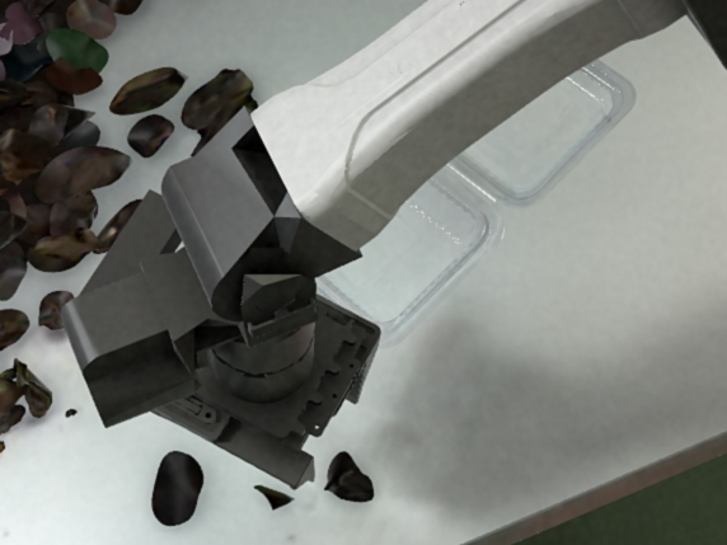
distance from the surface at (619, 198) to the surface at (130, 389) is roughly 17.5 inches
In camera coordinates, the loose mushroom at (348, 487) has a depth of 35.4 inches.
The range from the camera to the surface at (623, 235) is 37.5 inches.
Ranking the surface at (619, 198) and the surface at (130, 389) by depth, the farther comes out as the surface at (619, 198).
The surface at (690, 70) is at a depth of 39.4 inches.
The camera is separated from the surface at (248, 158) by 24.0 inches.
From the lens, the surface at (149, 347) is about 25.2 inches away.
